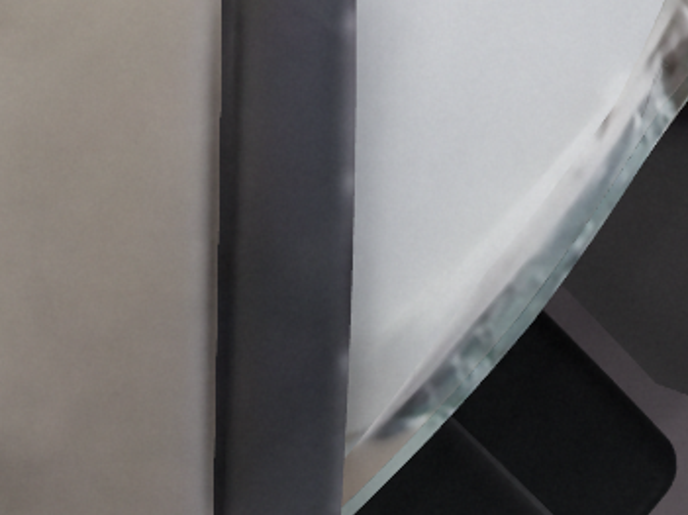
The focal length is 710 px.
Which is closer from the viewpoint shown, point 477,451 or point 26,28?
point 26,28

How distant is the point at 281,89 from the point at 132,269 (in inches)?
2.20

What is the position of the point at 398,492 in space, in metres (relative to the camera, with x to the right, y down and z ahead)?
(0.035, 0.135, 0.399)

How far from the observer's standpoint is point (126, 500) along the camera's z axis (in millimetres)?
169

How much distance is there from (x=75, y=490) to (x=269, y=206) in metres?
0.088

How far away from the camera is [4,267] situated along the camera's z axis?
0.159m

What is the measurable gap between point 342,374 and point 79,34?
10.4 cm

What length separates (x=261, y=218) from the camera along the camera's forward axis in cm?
17.0

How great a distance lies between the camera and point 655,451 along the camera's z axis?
0.752 metres

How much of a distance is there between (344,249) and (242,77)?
48mm

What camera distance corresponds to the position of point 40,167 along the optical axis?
15.7cm

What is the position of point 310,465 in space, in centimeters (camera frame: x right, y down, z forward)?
(-0.7, 5.3, 17.7)

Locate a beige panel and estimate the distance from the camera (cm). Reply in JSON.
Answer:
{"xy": [163, 290], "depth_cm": 16.6}

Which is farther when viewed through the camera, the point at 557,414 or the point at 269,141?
the point at 557,414

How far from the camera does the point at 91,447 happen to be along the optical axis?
0.167m

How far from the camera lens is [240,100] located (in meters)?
0.164

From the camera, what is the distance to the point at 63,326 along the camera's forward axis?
0.163m
